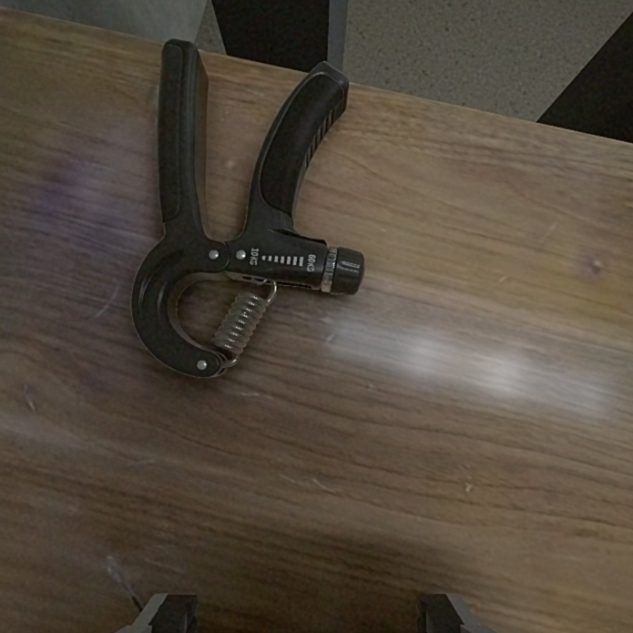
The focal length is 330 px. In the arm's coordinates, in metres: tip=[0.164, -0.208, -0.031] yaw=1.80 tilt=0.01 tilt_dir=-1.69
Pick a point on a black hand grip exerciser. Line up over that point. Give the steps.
Black hand grip exerciser: at (189, 256)
Going straight down, the gripper lands at: (308, 564)
Error right in the image ~ -0.052 m
Error up in the image ~ 0.136 m
Image right, in the arm's axes = (cos(yaw), sin(yaw)) = (cos(1.80), sin(1.80)) = (-0.227, 0.974)
Image up, in the arm's axes = (-sin(yaw), cos(yaw)) = (-0.974, -0.227)
Move = error right * image right + error up * image up = -0.052 * (-0.227, 0.974) + 0.136 * (-0.974, -0.227) = (-0.121, -0.082) m
Goal = tip + move = (0.164, -0.208) + (-0.121, -0.082) = (0.043, -0.290) m
Length of the move = sqrt((-0.121)**2 + (-0.082)**2) = 0.146 m
Lined up to begin with (within 0.02 m)? 0.146 >= 0.02, so no
